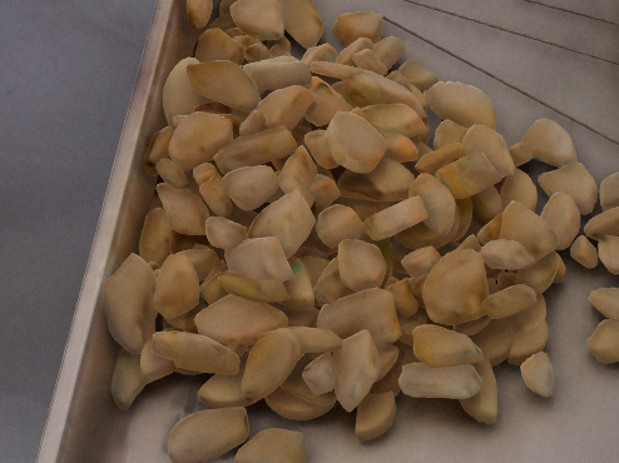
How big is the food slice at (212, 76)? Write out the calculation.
Physical size ≈ 4.4 cm
Opposite edges: (185, 66), (259, 95)
Apparent size = √((259 - 185)² + (95 - 66)²) = 79 px
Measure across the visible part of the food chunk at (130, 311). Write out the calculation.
Physical size ≈ 4.9 cm
Opposite edges: (128, 256), (132, 353)
Apparent size = √((132 - 128)² + (353 - 256)²) = 97 px
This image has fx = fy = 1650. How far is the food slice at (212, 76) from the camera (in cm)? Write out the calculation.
Distance = focal length · physical size / apparent size = 1650 · 4.4 / 79 = 91.9 cm
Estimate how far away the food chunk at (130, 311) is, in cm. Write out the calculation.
Distance = focal length · physical size / apparent size = 1650 · 4.9 / 97 = 83.4 cm
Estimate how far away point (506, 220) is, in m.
0.85
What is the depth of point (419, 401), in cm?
82.9
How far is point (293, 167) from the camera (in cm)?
84.5
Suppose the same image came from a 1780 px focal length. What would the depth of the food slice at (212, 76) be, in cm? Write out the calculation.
Distance = focal length · physical size / apparent size = 1780 · 4.4 / 79 = 99.1 cm
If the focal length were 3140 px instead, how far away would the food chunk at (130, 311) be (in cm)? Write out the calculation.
Distance = focal length · physical size / apparent size = 3140 · 4.9 / 97 = 158.6 cm
